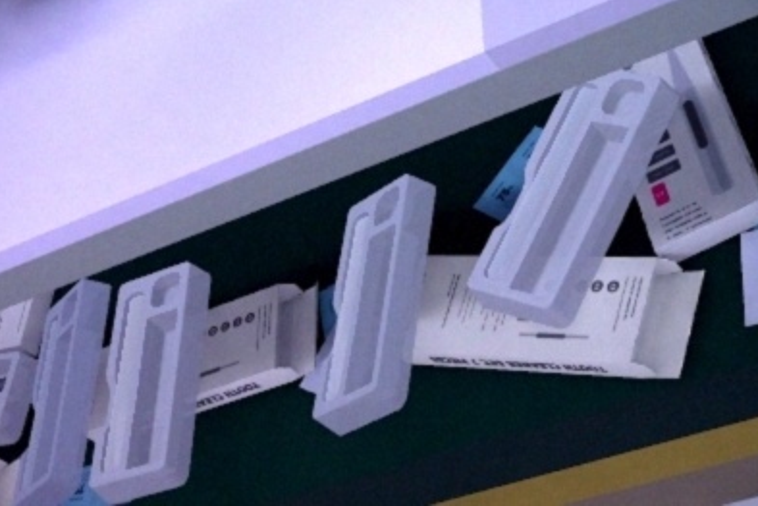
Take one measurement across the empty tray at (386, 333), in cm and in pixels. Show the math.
True size: about 24.5 cm
Edges: (355, 428), (400, 177)
Apparent size = sqrt((400 - 355)^2 + (428 - 177)^2) = 255 px
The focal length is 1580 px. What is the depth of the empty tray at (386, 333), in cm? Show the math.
Depth = focal length * true size / apparent size = 1580 * 24.5 / 255 = 151.8 cm
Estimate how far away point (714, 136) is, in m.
1.340
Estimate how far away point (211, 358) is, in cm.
155.1
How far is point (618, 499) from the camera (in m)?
1.246
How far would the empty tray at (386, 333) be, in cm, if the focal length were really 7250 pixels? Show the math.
Depth = focal length * true size / apparent size = 7250 * 24.5 / 255 = 696.6 cm
